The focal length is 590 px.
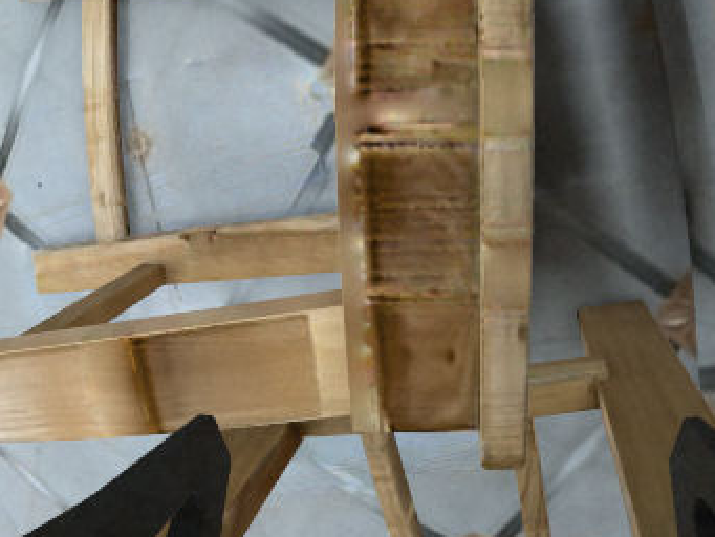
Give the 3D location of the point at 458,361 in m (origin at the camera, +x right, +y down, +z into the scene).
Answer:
(0.040, 0.038, 0.231)

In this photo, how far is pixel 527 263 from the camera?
0.203m

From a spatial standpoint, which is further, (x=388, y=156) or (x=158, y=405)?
(x=158, y=405)

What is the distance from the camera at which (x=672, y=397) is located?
11.94 inches

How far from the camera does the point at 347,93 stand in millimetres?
210

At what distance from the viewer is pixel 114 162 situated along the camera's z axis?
0.557 meters

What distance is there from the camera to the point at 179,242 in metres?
0.544

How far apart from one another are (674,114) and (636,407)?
26.1cm

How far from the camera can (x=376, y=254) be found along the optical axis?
0.225 metres

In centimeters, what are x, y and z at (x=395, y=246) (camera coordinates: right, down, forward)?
(1.4, -0.8, 22.3)

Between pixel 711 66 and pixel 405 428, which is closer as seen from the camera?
pixel 405 428

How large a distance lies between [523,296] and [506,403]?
45mm

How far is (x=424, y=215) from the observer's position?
0.217 metres

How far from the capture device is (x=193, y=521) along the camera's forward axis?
0.100 meters

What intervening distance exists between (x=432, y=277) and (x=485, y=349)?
1.33 inches

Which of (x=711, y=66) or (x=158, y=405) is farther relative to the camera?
(x=711, y=66)

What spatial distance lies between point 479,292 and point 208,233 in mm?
363
